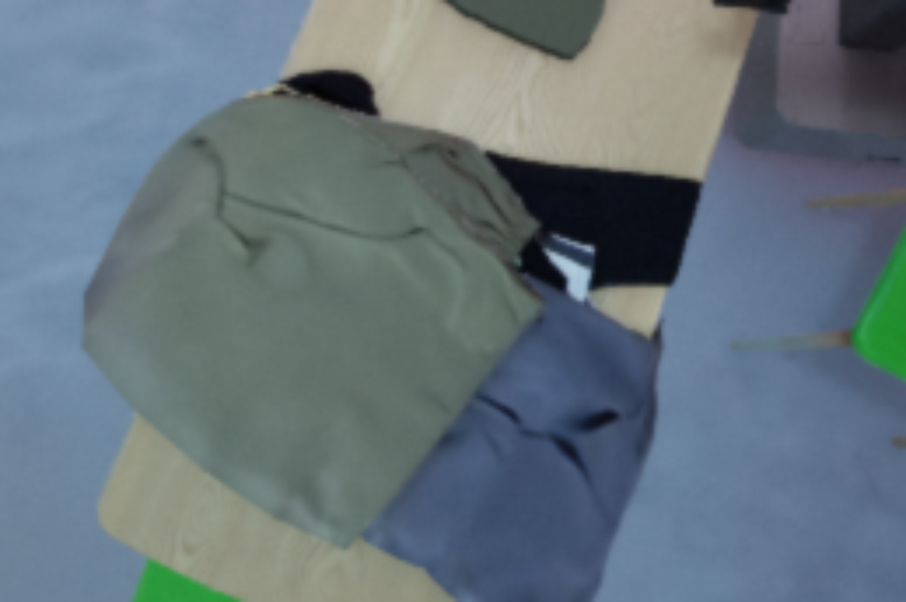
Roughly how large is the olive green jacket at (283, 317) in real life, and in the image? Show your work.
Actual span ≈ 49.6 cm
Edge pixels: (178, 449), (435, 129)
Span in pixels = √((435 - 178)² + (449 - 129)²) = 410 px
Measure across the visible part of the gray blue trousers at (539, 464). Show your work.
Actual span ≈ 38.7 cm
Edge pixels: (456, 601), (624, 326)
Span in pixels = √((624 - 456)² + (601 - 326)²) = 322 px
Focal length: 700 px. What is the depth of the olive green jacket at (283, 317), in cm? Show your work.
Depth = focal length × actual span / span in pixels = 700 × 49.6 / 410 = 84.7 cm
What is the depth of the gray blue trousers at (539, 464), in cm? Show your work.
Depth = focal length × actual span / span in pixels = 700 × 38.7 / 322 = 84.1 cm
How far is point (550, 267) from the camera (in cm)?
89.1
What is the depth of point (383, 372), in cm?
81.7
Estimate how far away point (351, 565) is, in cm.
86.9
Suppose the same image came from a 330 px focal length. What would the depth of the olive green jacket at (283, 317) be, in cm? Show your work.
Depth = focal length × actual span / span in pixels = 330 × 49.6 / 410 = 39.9 cm
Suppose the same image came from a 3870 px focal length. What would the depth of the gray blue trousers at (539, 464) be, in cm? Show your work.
Depth = focal length × actual span / span in pixels = 3870 × 38.7 / 322 = 465.1 cm
